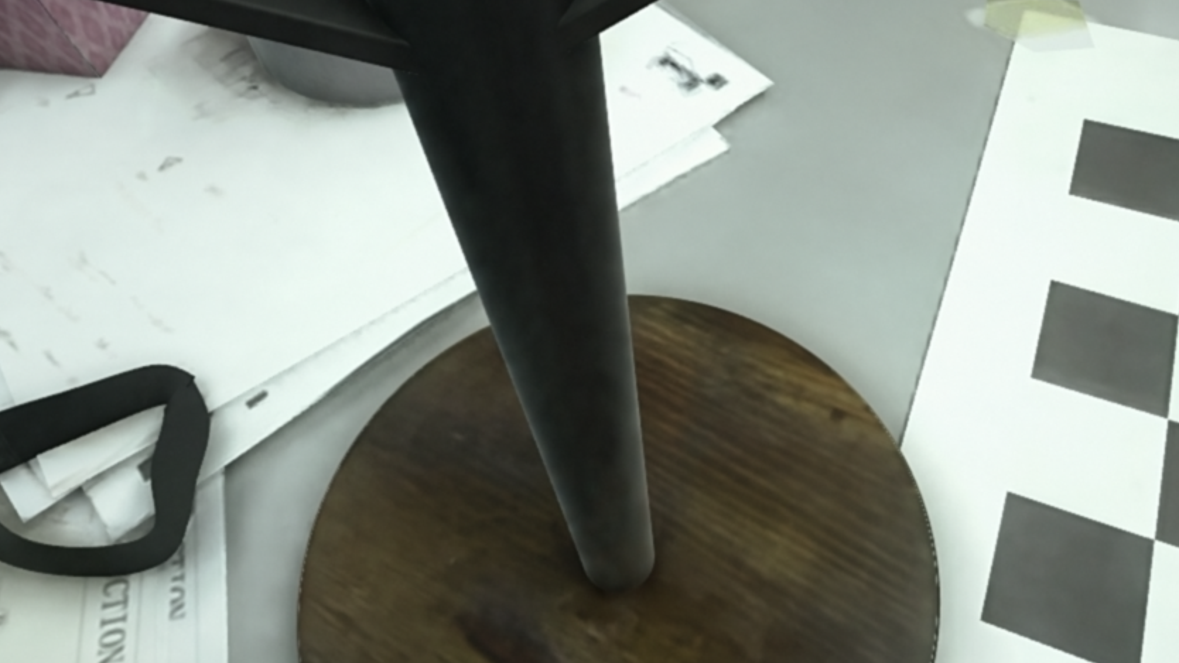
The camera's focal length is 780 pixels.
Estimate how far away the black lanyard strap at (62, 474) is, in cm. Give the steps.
Actual size: about 5.6 cm
Edge pixels: (39, 398), (95, 576)
Size in the image = sqrt((95 - 39)^2 + (576 - 398)^2) = 187 px
Depth = focal length * actual size / size in the image = 780 * 5.6 / 187 = 23.4 cm
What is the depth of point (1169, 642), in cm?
20.5
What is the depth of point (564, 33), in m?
0.063
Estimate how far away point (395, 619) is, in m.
0.203
